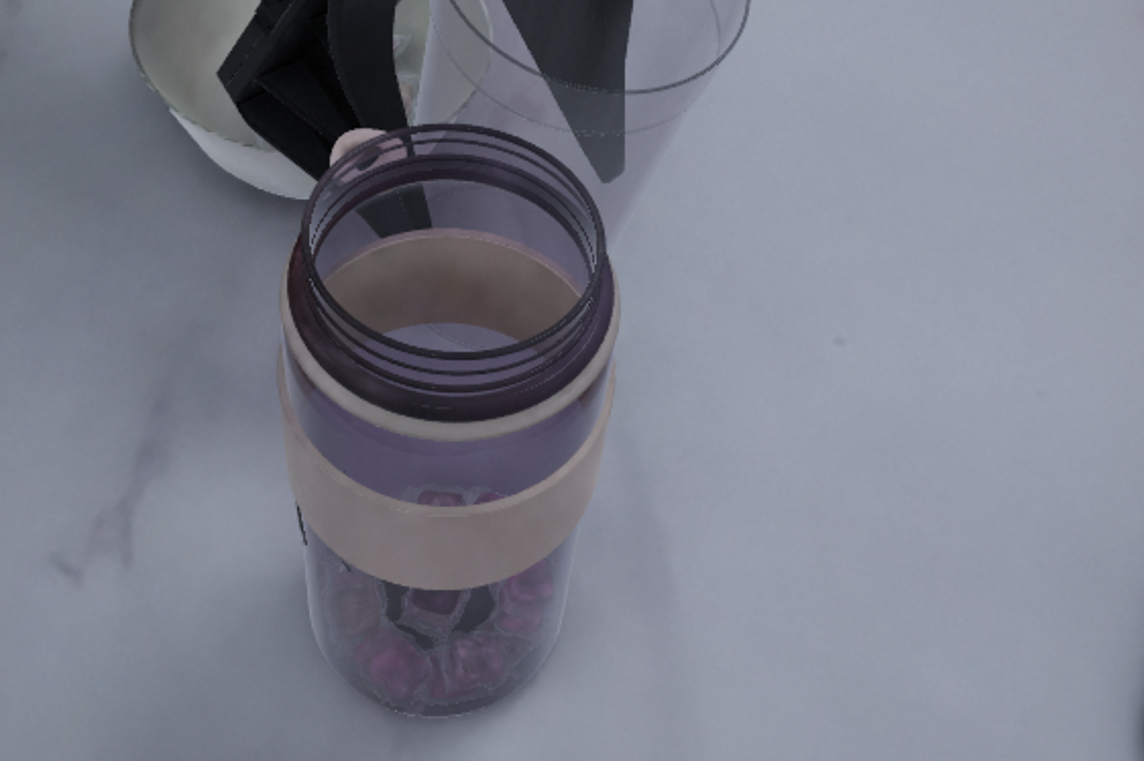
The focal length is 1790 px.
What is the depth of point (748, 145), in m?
0.68
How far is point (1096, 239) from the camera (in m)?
0.67
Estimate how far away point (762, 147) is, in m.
0.68
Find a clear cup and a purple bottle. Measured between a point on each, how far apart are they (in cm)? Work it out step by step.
Clear cup: pixel (558, 27), depth ≈ 54.4 cm
Purple bottle: pixel (511, 393), depth ≈ 39.1 cm
Offset across the image ≈ 10.1 cm
Depth offset = 54.4 - 39.1 = 15.3 cm
Straight-line distance = √(offset across the image² + depth offset²) = √(10.1² + 15.3²) = 18.3 cm
